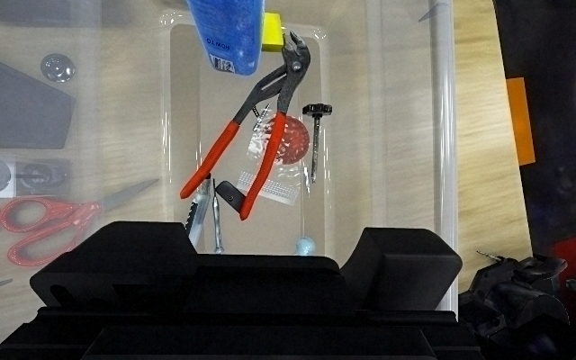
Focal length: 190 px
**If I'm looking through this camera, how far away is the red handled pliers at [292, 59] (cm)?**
23.5 cm, roughly.

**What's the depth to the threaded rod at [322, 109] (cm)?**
The depth is 22.0 cm.

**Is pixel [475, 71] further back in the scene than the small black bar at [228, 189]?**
Yep

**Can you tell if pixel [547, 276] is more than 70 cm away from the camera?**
Nope

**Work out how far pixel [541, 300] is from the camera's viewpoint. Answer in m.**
Somewhere near 0.264 m.

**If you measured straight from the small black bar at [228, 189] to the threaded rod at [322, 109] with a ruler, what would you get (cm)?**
My estimate is 14.7 cm.

